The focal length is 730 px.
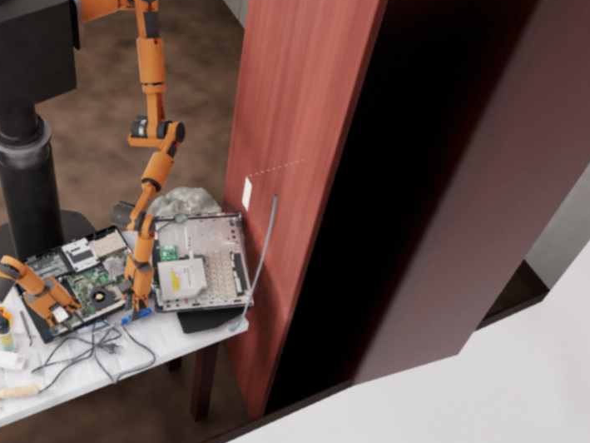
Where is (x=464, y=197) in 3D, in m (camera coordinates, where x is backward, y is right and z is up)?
(-2.016, 0.470, 0.066)

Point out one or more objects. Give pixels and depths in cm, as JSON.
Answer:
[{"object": "black cooling fan", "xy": [101, 299], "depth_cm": 204.3}, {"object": "wooden-handled soldering iron", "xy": [21, 390], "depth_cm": 183.5}, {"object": "black power cord", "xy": [111, 347], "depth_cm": 196.2}, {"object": "silver laptop cover", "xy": [225, 285], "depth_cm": 207.4}, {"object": "yellow green bottle", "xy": [6, 340], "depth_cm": 186.6}, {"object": "silver hard drive caddy", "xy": [88, 260], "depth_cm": 211.5}]

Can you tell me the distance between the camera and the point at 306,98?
1.64 meters

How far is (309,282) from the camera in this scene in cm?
206.7

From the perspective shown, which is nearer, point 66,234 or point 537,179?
point 537,179

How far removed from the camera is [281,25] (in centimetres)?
169.4

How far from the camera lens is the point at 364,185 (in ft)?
5.86

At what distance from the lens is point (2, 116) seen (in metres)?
1.80

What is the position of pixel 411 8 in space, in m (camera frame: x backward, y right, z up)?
(-1.381, 0.221, 0.403)

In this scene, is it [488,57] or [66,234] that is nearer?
[488,57]

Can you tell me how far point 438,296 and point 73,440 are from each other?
1367 millimetres

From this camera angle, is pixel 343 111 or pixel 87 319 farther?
pixel 87 319

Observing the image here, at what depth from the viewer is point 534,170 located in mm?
2042

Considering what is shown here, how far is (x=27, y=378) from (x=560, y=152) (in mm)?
1555

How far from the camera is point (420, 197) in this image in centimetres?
192.9

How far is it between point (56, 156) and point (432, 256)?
193.1cm

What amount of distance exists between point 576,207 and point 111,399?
6.432 feet

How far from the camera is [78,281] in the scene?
6.831 ft
